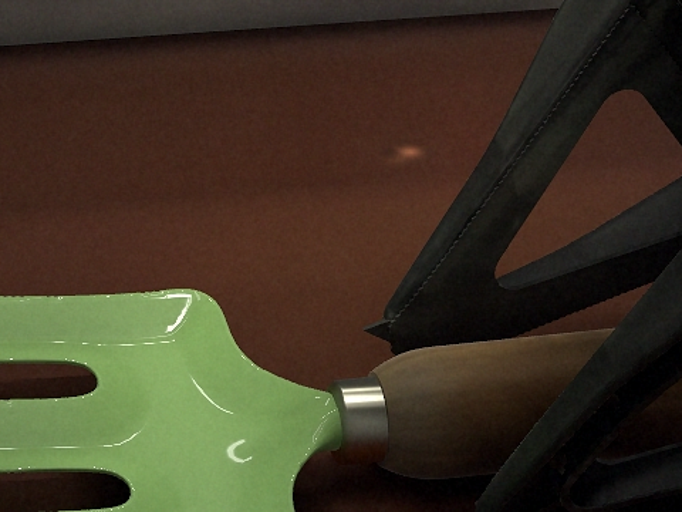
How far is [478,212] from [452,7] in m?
0.130

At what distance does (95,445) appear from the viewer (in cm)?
51.4

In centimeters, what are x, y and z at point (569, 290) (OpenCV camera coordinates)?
(3.9, 0.6, 55.0)

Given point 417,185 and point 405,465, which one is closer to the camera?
point 405,465

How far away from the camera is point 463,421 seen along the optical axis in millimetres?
517

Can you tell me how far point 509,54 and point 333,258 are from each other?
0.278ft

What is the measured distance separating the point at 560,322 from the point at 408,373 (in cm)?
5.9

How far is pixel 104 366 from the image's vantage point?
20.74 inches

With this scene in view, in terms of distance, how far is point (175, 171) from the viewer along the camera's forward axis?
23.68 inches

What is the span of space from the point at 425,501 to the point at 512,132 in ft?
0.206

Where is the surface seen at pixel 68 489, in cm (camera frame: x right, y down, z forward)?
(-4.4, 3.8, 52.0)

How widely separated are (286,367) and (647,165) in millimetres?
100

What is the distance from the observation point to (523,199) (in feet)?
1.758

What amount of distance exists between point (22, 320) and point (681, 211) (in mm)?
116

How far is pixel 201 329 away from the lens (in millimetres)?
538

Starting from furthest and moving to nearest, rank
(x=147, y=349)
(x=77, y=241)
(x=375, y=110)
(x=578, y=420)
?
(x=375, y=110)
(x=77, y=241)
(x=147, y=349)
(x=578, y=420)

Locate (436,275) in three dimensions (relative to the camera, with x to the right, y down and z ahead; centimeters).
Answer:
(1.6, 0.3, 53.9)

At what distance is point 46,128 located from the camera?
24.04 inches

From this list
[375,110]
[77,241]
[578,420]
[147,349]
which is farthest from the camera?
[375,110]

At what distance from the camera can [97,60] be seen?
63.3 cm

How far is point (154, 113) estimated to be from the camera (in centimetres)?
61.8

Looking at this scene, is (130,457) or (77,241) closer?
(130,457)

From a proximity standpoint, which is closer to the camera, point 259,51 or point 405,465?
point 405,465
